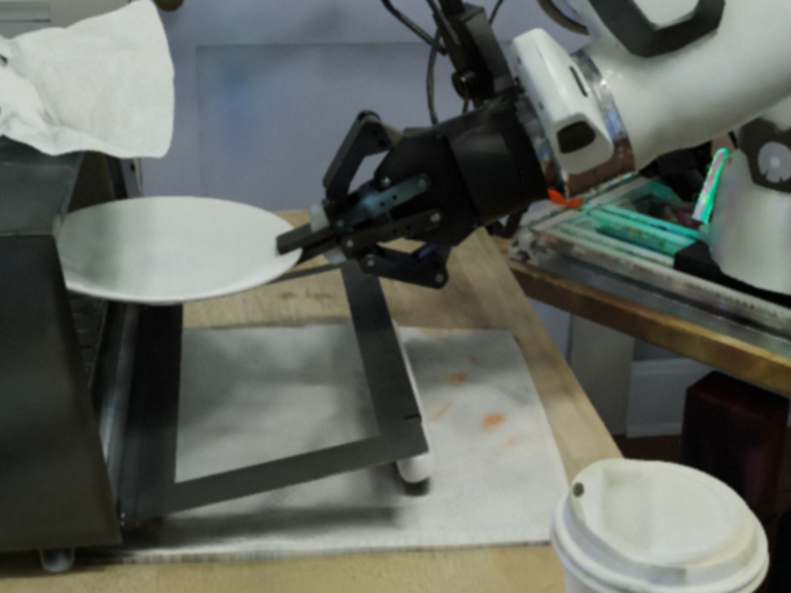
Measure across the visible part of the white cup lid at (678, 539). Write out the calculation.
Physical size ~ 9.2 cm
Endpoints: (551, 518), (767, 554)
Size in the image = sqrt((767 - 551)**2 + (554 - 518)**2) = 219 px
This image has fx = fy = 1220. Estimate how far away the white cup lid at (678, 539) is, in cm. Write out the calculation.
Depth = focal length * physical size / size in the image = 1220 * 9.2 / 219 = 51.3 cm
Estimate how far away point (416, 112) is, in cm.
220.5
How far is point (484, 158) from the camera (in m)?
0.756
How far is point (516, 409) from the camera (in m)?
0.839
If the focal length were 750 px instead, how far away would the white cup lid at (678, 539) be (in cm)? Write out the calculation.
Depth = focal length * physical size / size in the image = 750 * 9.2 / 219 = 31.5 cm
